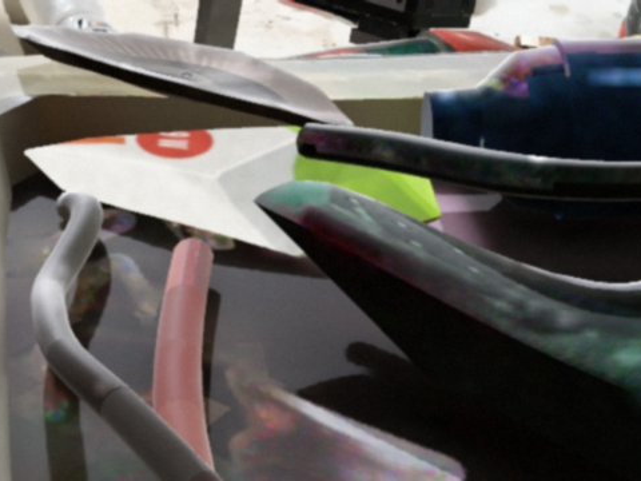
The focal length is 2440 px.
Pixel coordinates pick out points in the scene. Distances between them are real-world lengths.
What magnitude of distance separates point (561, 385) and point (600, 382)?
0.01 meters

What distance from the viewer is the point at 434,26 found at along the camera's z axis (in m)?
1.04

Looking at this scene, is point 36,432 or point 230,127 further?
point 230,127

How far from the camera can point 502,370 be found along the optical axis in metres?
0.69

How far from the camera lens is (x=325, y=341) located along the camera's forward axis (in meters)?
0.76

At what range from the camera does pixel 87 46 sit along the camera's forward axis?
2.881ft

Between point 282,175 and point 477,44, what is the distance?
0.20m

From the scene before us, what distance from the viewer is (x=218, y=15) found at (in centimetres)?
111.0

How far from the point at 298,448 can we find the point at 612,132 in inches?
7.13

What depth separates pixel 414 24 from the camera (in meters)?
1.02

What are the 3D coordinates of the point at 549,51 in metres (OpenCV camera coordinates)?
(0.078, -0.064, 0.831)

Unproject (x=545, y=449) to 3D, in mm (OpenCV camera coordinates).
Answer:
(65, 60, 704)

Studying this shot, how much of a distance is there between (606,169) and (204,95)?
179mm

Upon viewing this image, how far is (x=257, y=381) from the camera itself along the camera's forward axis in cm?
73.4

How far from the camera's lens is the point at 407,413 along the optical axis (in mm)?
721

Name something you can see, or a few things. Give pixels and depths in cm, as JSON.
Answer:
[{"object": "red hose", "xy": [179, 409], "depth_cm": 68.5}]

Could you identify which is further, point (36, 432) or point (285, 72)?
point (285, 72)

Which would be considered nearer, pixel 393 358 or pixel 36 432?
pixel 36 432
